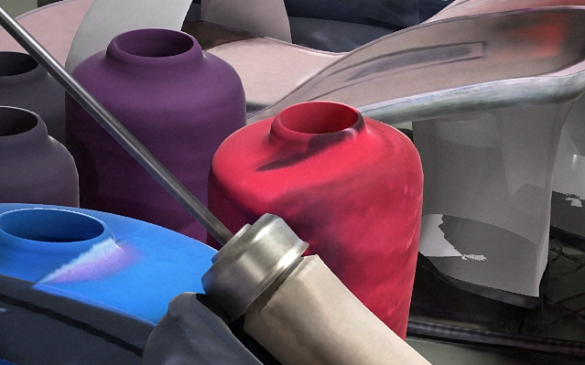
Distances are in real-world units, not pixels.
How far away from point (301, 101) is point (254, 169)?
16.0 centimetres

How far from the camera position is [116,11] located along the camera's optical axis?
2.188 ft

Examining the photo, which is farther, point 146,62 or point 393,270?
point 146,62

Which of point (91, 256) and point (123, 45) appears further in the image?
point (123, 45)

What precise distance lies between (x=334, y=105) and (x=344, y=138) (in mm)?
15

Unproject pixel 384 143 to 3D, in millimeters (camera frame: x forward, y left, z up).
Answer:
(453, -18, 8)

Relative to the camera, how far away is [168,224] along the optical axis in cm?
49.3

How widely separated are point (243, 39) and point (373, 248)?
29.0cm

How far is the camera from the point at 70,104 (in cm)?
49.6

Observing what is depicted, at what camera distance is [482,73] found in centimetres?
56.7

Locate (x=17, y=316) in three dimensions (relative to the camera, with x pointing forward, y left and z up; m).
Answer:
(0.365, 0.044, -0.022)

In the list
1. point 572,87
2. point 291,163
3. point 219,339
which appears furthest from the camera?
point 572,87

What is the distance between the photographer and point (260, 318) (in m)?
0.35

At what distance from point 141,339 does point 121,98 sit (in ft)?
0.41

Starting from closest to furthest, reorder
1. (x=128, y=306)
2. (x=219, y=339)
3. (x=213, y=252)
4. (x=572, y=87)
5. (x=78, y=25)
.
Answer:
(x=219, y=339) < (x=128, y=306) < (x=213, y=252) < (x=572, y=87) < (x=78, y=25)

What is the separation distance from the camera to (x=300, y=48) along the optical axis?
0.72 metres

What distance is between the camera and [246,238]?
1.154 ft

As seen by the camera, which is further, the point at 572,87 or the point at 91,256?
the point at 572,87

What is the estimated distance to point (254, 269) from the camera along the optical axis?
351mm

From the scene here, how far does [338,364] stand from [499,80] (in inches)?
8.56

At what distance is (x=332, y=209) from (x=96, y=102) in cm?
8.8

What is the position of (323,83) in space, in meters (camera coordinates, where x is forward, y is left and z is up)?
(0.599, -0.008, 0.026)

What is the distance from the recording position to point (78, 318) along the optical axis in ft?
1.21
